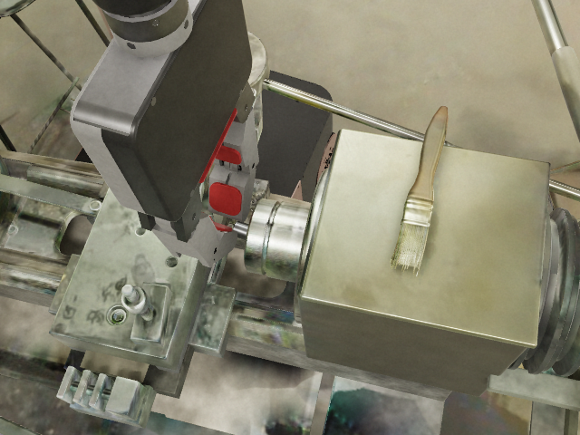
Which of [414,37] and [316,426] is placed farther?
[414,37]

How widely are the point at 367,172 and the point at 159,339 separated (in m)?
0.228

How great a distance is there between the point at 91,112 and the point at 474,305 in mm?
298

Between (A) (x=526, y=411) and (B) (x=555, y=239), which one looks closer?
(B) (x=555, y=239)

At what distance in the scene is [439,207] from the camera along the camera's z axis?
0.516 metres

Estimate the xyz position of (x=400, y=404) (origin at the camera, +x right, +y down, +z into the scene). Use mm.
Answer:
(118, 200, 700)

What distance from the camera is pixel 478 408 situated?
140.2cm

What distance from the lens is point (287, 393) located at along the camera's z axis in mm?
752

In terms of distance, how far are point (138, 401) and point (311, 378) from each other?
0.231 metres

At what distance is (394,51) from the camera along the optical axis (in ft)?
6.057

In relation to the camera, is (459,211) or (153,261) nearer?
(459,211)

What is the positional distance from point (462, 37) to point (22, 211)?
4.736ft

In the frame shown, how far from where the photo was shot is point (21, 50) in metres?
1.934

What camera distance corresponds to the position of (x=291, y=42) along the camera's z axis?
1884 millimetres

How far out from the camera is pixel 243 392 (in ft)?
2.478

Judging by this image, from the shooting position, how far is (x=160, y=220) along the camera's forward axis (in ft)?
1.539

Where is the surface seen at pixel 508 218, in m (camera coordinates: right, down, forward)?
(0.170, 0.001, 0.507)
